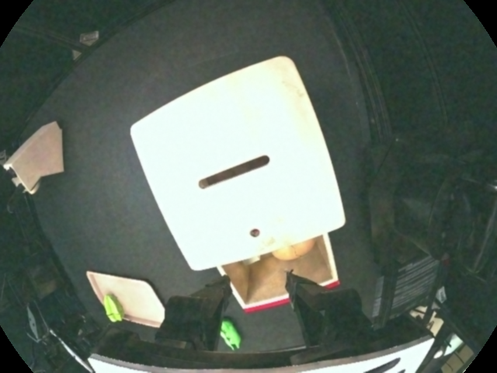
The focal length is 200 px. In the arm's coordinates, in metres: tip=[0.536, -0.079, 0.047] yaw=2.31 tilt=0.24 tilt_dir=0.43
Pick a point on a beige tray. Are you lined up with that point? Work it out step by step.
Beige tray: pixel (147, 301)
Going straight down, the gripper lands at: (260, 244)
Offset right in the picture ~ -0.237 m
Offset up in the picture ~ -0.203 m
Picture right, in the arm's axes = (cos(yaw), sin(yaw)) = (cos(2.31), sin(2.31)) = (-0.674, 0.739)
Picture up, in the arm's axes = (-sin(yaw), cos(yaw)) = (-0.739, -0.674)
Move = offset right * picture right + offset up * picture up = -0.237 * (-0.674, 0.739) + (-0.203) * (-0.739, -0.674) = (0.310, -0.038) m
New position = tip + move = (0.536, -0.079) + (0.310, -0.038) = (0.846, -0.117) m
Distance to move = sqrt(0.310**2 + (-0.038)**2) = 0.312 m
Lined up (within 0.02 m)? 0.312 >= 0.02, so no
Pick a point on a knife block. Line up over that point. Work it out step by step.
Knife block: pixel (34, 162)
Going straight down, the gripper lands at: (260, 244)
Offset right in the picture ~ -0.409 m
Offset up in the picture ~ 0.110 m
Picture right, in the arm's axes = (cos(yaw), sin(yaw)) = (cos(2.31), sin(2.31)) = (-0.674, 0.739)
Picture up, in the arm's axes = (-sin(yaw), cos(yaw)) = (-0.739, -0.674)
Move = offset right * picture right + offset up * picture up = -0.409 * (-0.674, 0.739) + 0.110 * (-0.739, -0.674) = (0.194, -0.376) m
New position = tip + move = (0.536, -0.079) + (0.194, -0.376) = (0.730, -0.455) m
Distance to move = sqrt(0.194**2 + (-0.376)**2) = 0.423 m
Lined up to begin with (within 0.02 m)? 0.423 >= 0.02, so no
